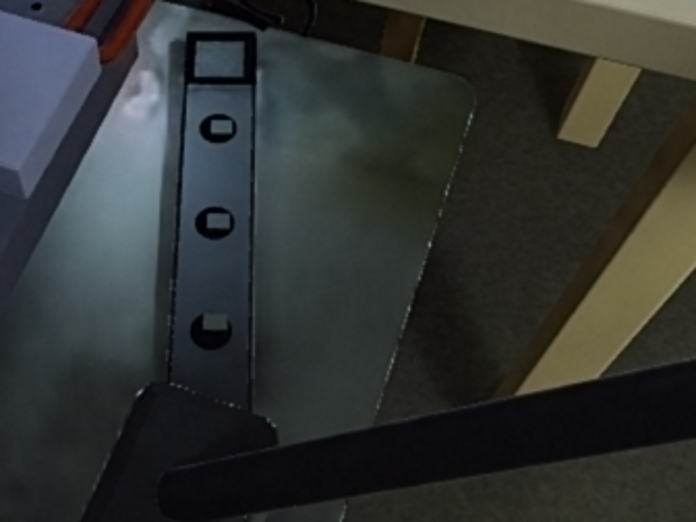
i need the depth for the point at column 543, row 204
133.5 cm
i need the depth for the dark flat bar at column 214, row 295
35.0 cm
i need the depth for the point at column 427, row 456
22.4 cm
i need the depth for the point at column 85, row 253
37.4 cm
